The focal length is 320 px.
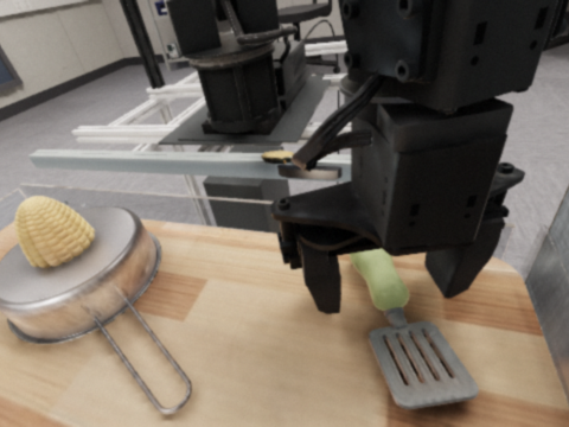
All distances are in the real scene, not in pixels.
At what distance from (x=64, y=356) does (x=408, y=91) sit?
206 mm

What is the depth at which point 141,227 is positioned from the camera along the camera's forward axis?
0.208 meters

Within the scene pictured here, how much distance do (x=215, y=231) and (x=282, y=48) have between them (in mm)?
313

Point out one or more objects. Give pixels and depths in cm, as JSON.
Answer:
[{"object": "silver metal pan", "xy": [80, 291], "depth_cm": 16.7}, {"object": "yellow corn", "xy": [58, 241], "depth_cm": 17.5}]

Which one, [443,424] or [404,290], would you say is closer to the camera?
[443,424]

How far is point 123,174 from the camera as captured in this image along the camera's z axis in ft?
5.443

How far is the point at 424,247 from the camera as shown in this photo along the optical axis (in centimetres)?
10.4

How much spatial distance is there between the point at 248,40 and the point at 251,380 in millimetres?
281

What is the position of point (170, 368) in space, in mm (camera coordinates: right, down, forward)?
(-58, 78, 156)

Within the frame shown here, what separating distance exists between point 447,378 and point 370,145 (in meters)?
0.100

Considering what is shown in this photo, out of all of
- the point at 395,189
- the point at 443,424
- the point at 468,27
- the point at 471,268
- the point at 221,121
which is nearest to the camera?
the point at 468,27

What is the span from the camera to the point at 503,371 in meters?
0.138

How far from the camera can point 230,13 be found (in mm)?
303

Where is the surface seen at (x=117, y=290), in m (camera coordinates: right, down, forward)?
(-0.098, 0.045, 0.180)

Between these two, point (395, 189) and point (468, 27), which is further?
point (395, 189)

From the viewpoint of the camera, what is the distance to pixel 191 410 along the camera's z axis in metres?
0.139

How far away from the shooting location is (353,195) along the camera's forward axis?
5.15 inches

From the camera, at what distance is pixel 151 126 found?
1.468ft
